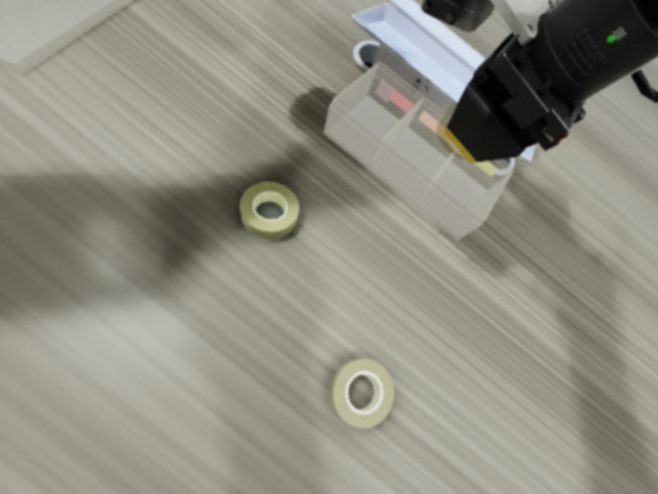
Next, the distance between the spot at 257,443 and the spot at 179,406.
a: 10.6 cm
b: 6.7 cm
b
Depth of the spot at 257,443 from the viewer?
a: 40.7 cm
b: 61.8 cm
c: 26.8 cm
c
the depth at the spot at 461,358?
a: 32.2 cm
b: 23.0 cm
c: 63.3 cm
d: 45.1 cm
a
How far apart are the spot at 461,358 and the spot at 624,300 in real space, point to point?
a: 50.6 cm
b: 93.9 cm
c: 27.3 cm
c
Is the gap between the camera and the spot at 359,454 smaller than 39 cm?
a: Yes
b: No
a
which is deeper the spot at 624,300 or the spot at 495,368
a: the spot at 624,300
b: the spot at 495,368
a
